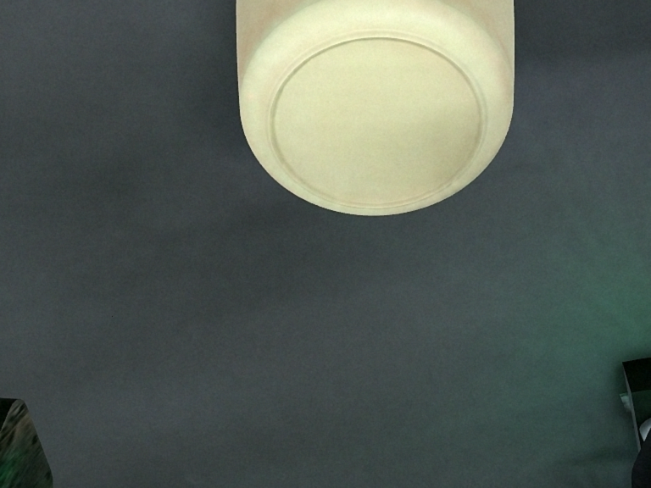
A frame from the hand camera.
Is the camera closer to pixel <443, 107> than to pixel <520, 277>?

yes

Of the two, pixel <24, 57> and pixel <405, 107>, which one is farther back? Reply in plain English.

Of pixel <24, 57> and pixel <405, 107>, the one sitting further away is pixel <24, 57>.

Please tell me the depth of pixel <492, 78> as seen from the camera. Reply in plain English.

Pixel <492, 78> lies at roughly 0.142 m from the camera.

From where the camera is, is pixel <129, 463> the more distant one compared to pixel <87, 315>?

yes

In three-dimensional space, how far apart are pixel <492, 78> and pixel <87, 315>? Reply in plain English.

Between pixel <492, 78> and pixel <87, 315>, the distance is 0.253 m.

